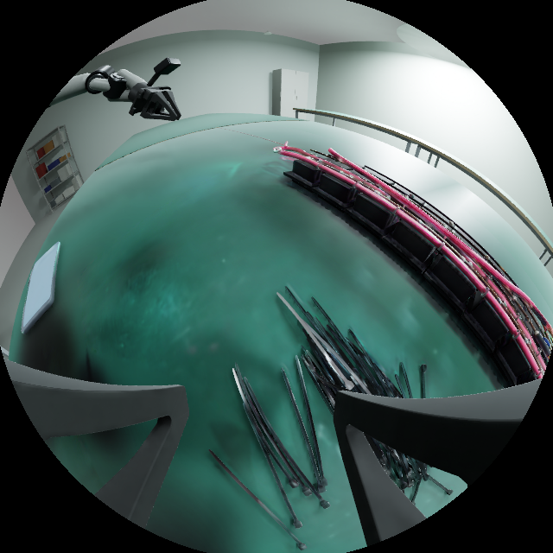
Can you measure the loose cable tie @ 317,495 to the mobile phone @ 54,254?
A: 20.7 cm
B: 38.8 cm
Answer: B
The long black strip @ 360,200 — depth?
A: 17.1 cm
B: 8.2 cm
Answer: A
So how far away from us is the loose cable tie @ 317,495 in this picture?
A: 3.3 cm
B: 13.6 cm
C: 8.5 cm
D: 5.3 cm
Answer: D
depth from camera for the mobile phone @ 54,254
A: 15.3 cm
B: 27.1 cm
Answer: A
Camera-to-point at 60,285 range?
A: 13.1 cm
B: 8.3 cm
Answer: A
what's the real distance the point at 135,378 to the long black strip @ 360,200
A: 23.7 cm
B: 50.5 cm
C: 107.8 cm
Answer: A
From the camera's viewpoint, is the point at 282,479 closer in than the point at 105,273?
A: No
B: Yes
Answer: B
